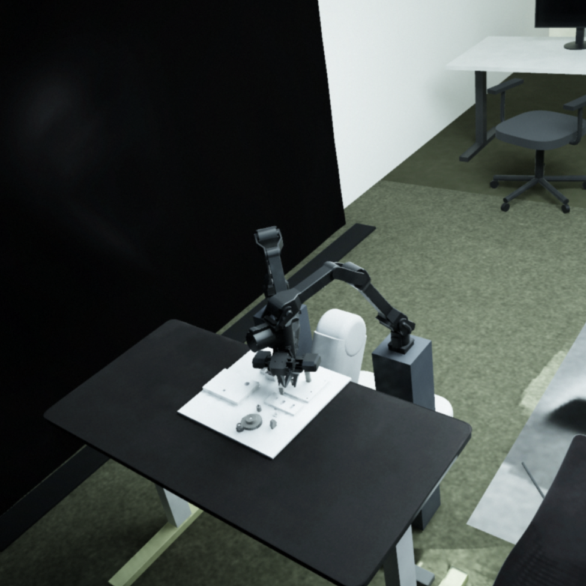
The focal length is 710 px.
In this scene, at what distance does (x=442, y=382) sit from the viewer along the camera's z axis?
10.723ft

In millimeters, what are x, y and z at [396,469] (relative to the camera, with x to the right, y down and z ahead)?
(269, 459, 1832)

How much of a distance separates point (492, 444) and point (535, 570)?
4.609 feet

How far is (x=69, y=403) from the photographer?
2273 mm

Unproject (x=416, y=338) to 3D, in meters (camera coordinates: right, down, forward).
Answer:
(0.402, 0.148, 2.290)

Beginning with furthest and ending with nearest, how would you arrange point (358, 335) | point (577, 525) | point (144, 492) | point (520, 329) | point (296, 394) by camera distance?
point (520, 329) → point (144, 492) → point (358, 335) → point (296, 394) → point (577, 525)

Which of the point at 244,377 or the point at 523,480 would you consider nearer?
the point at 244,377

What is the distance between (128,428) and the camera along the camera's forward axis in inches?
83.66

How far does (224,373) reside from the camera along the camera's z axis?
225.0 cm

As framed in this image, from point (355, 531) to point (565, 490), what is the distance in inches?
20.22

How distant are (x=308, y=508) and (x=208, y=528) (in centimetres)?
112.3

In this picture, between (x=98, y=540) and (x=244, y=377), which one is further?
(x=98, y=540)

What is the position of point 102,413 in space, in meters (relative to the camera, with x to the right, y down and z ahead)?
(-0.596, 0.378, 2.206)

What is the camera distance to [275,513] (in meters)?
1.77

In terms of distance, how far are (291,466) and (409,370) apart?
52.6cm

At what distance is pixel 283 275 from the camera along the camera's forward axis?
218.3cm

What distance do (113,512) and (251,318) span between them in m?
1.38

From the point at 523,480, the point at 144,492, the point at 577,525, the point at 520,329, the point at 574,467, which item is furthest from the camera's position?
the point at 520,329

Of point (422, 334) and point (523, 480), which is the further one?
point (422, 334)

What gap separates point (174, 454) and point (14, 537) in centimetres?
126.4

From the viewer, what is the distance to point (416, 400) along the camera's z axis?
2.28 m

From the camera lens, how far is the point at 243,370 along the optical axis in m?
2.27

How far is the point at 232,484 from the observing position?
6.140 ft
